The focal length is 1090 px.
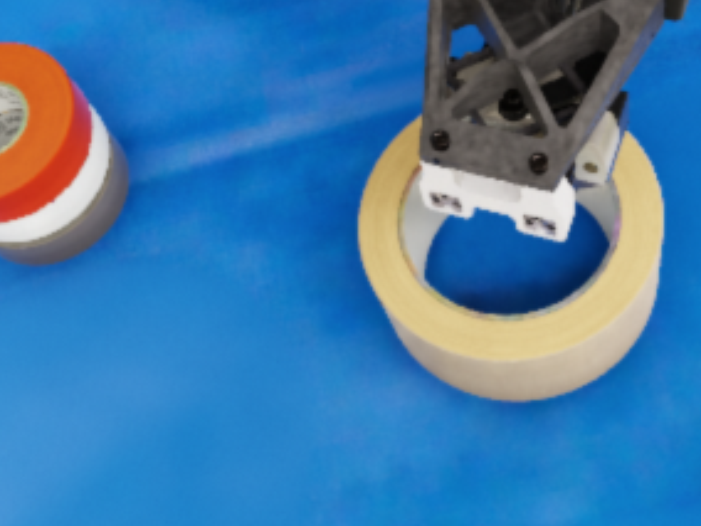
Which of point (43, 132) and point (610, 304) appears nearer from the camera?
point (610, 304)

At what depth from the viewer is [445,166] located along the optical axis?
0.311m

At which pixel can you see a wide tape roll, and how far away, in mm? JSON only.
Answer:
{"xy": [581, 332], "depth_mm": 369}

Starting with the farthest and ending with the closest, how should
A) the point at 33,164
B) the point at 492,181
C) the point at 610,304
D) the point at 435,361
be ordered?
the point at 33,164 > the point at 435,361 > the point at 610,304 > the point at 492,181

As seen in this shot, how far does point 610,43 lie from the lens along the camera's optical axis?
1.017 ft

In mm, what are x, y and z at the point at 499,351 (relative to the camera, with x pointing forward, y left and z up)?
(372, -52, -31)

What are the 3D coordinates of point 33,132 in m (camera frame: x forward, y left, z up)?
(0.440, 0.125, 0.052)

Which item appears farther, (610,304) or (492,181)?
(610,304)

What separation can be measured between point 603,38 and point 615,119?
0.025 metres

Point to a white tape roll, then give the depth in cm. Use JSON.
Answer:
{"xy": [90, 176], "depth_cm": 45.8}

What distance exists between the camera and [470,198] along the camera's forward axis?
325 mm

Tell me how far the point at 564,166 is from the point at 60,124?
22.4 centimetres

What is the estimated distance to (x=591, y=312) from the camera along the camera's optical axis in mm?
371

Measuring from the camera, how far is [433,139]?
307 mm

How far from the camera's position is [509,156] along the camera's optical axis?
304mm

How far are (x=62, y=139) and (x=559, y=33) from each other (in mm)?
217

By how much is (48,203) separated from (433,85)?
19.9cm

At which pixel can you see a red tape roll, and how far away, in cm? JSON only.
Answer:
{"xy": [1, 191], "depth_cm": 43.2}

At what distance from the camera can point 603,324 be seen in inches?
14.52

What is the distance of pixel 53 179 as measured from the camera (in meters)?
0.439

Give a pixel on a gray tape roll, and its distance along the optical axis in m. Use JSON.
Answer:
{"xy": [77, 233], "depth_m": 0.467}
